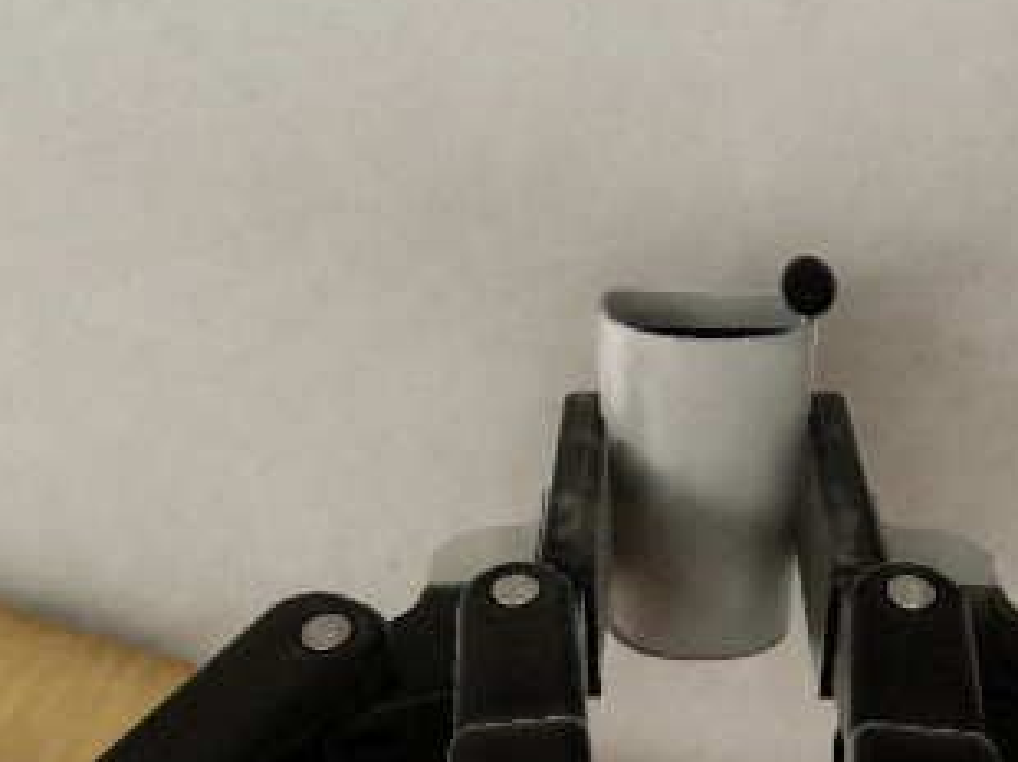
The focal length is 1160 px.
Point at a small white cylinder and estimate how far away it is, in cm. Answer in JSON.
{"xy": [727, 520], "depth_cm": 15.1}
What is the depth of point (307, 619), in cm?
11.5
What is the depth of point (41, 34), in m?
0.16
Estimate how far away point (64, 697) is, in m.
0.21
